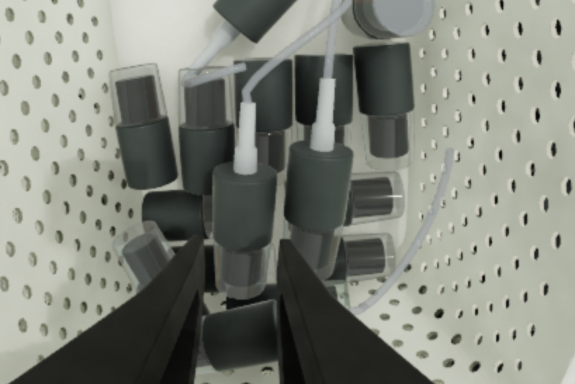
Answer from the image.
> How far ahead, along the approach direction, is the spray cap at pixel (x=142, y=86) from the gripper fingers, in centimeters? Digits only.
4.3
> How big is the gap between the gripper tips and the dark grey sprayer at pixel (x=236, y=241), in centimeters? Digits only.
1.1
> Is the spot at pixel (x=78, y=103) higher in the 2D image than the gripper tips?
Yep.
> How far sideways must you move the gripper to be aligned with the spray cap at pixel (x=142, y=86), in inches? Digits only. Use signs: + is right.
-1.3
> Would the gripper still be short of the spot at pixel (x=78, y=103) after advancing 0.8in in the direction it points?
Yep.
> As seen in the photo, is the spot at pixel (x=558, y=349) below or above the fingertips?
Below.
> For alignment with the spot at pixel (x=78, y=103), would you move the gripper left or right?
left
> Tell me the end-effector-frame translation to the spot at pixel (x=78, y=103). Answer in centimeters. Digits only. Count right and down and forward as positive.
(-5.6, -3.1, 3.7)
